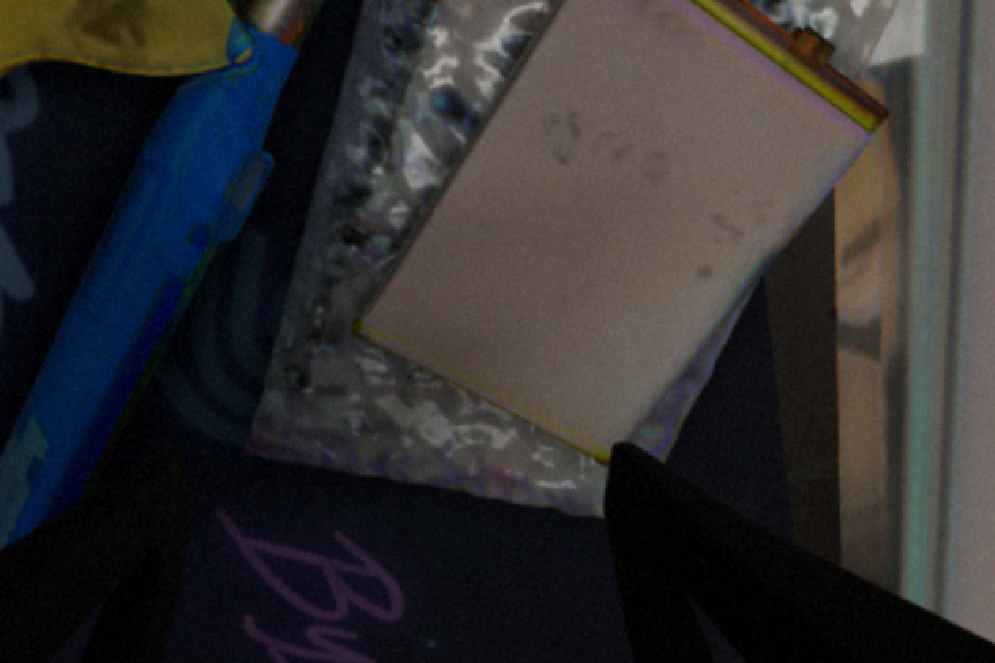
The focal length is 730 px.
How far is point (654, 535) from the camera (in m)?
0.094
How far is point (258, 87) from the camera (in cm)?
12.3
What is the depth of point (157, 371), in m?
0.159
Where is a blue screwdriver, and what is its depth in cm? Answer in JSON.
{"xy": [73, 428], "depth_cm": 14.1}
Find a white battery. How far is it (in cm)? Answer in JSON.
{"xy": [570, 204], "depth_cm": 13.6}
